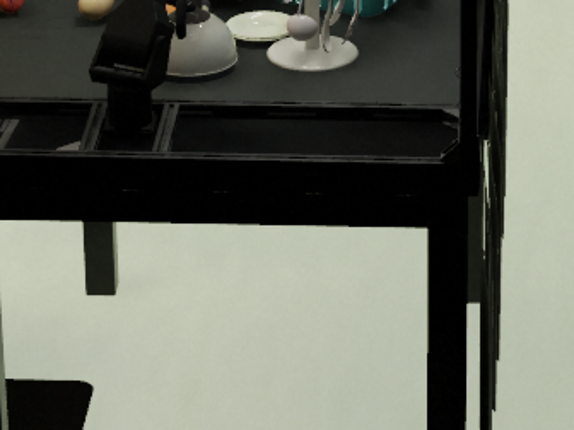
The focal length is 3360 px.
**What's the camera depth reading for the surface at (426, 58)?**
In camera coordinates, the surface at (426, 58) has a depth of 4.55m.

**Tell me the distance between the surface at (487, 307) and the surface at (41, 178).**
As the crow flies, the surface at (487, 307) to the surface at (41, 178) is 0.59m.

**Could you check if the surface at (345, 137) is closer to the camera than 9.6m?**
Yes.

